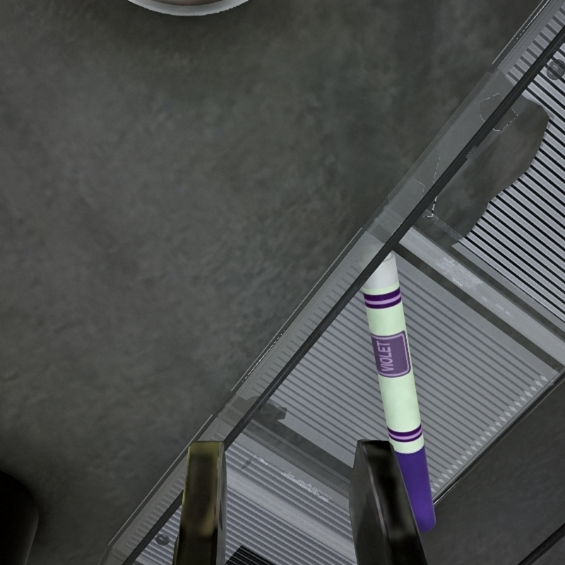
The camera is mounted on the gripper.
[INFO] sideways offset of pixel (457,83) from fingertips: 7.0 cm to the right
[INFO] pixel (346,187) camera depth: 21.6 cm
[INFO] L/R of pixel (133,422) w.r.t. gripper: Left
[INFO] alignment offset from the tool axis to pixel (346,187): 3.1 cm to the right, then 1.4 cm up
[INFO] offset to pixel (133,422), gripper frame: 6.4 cm to the left, then 9.5 cm down, then 10.4 cm forward
